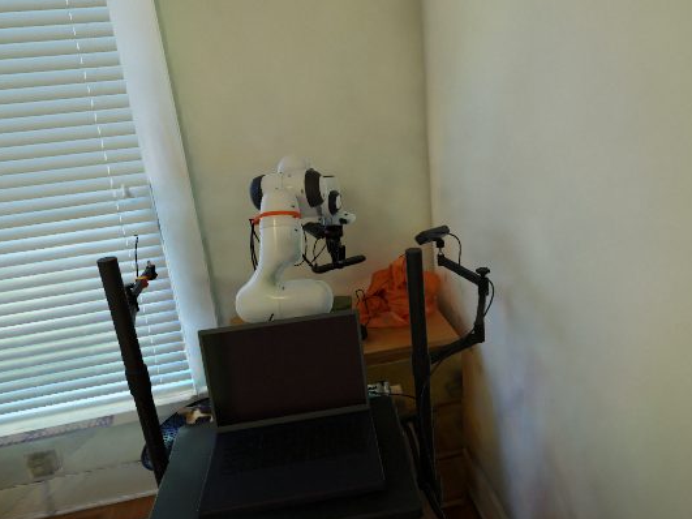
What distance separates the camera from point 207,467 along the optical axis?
3.940 feet

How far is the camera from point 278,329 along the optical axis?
123.7 cm

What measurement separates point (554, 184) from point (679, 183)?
1.325 feet

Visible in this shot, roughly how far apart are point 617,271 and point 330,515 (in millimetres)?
701

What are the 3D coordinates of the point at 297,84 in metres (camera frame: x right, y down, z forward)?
(-0.173, -0.644, 2.080)

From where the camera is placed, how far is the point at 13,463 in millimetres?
2366

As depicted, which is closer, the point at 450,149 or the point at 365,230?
the point at 450,149

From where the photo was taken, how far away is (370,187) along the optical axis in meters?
2.244

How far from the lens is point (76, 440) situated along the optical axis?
2379 mm

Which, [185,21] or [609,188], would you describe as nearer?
[609,188]

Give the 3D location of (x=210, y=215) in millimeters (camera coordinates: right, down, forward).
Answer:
(-511, -166, 2180)

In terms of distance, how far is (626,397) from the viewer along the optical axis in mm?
1060

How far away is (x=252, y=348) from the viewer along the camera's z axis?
4.071ft

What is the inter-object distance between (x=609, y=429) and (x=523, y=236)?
52.0 centimetres

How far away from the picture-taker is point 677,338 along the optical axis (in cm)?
88.6

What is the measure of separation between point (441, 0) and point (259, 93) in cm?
71.4

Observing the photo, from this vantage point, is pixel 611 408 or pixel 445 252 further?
pixel 445 252
